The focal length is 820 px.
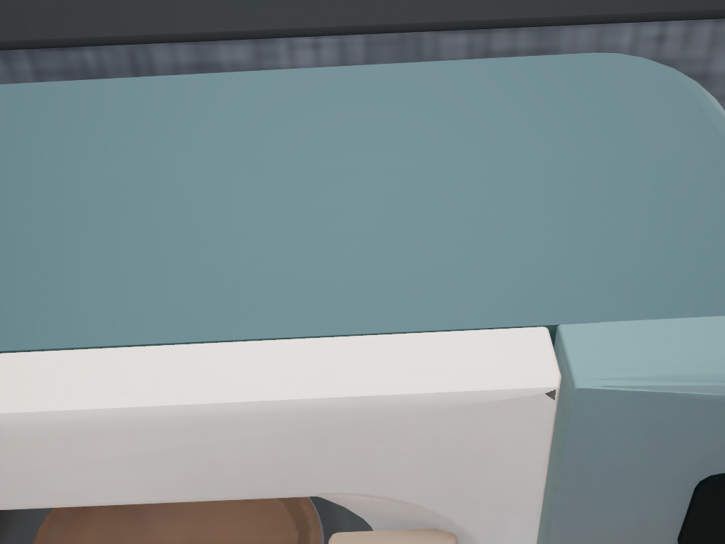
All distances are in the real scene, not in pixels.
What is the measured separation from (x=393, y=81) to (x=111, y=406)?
0.294 feet

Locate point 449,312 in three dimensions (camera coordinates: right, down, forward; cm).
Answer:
(1.2, 0.5, 10.9)

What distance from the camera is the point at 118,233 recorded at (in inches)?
4.99

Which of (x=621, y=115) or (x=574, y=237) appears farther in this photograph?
(x=621, y=115)

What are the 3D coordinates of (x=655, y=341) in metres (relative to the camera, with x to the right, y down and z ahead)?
(0.037, 0.009, 0.103)

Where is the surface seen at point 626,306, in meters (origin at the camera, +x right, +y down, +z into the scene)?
(0.035, 0.005, 0.108)

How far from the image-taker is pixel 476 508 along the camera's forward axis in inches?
4.43

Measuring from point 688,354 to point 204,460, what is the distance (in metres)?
0.062

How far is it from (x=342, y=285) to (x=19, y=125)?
0.262ft

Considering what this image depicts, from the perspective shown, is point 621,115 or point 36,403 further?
point 621,115

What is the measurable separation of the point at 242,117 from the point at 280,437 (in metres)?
0.072

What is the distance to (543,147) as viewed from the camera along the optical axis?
0.139 meters

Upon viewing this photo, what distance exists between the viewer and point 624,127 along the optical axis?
0.143 meters

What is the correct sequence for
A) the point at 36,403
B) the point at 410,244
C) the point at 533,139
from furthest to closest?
the point at 533,139 → the point at 410,244 → the point at 36,403

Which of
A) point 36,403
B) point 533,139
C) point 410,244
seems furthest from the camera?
point 533,139

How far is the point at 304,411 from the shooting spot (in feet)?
0.327

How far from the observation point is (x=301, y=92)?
160mm

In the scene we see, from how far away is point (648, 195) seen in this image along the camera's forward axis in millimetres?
127

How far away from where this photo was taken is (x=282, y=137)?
14.7 cm

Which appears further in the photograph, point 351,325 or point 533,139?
point 533,139

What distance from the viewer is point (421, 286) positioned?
0.371 ft

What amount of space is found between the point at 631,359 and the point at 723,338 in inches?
0.49

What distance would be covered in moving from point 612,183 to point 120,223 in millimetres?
78
